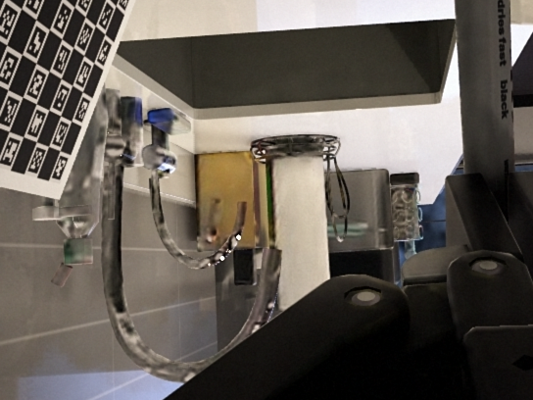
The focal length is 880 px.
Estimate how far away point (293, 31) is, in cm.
147.5
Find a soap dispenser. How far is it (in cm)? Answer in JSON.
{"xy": [47, 214], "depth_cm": 80.2}
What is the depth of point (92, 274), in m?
1.263
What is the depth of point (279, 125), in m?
1.566
